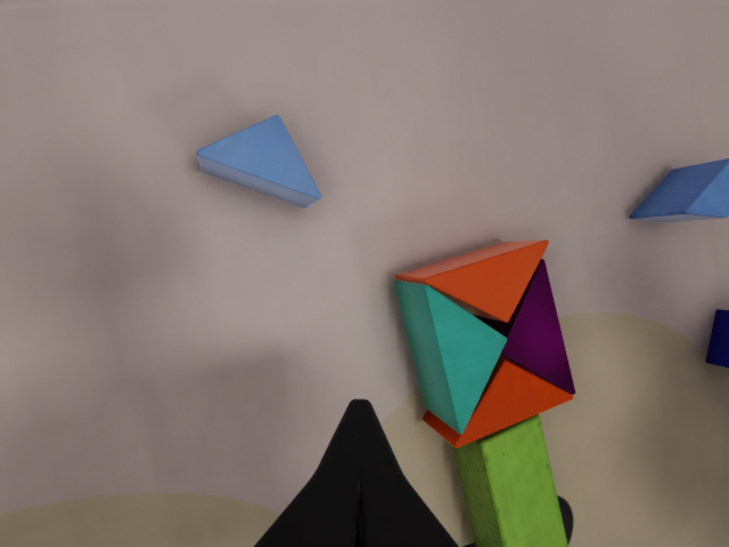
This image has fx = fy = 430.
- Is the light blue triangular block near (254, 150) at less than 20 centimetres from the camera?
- yes
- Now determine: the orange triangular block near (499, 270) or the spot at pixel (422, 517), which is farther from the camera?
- the orange triangular block near (499, 270)
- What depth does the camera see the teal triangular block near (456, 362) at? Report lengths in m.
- approx. 0.150 metres
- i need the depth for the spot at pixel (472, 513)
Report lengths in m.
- approx. 0.181 metres
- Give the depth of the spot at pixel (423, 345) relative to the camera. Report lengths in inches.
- approx. 6.3 inches
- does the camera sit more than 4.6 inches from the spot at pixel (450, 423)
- yes
